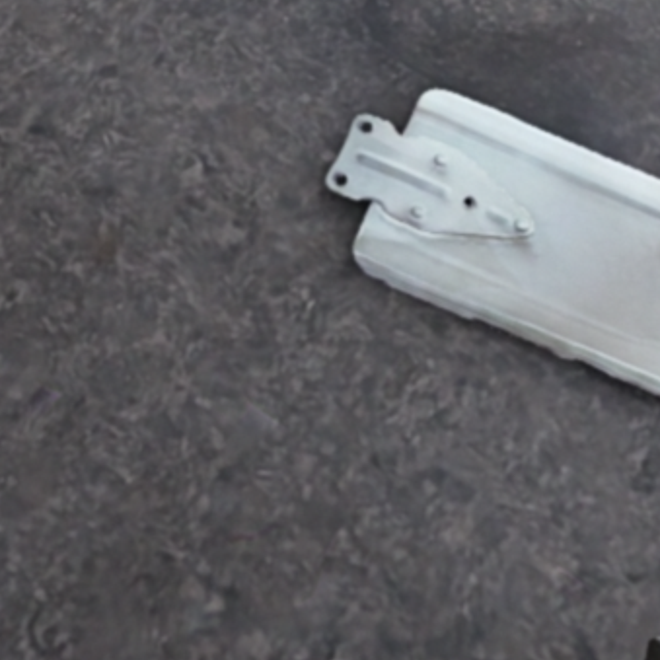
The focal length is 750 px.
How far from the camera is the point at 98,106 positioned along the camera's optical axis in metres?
0.408

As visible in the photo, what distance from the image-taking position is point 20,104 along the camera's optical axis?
0.403 meters

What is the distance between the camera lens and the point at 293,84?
1.390 ft

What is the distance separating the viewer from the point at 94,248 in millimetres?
392

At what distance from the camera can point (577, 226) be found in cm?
41.5

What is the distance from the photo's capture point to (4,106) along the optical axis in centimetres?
40.2

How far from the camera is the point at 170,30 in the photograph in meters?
0.423

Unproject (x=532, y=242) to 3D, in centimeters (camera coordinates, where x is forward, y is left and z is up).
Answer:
(41.1, -10.5, 5.1)

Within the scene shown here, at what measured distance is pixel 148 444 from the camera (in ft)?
1.231

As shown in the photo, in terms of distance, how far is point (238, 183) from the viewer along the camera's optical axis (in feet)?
1.338
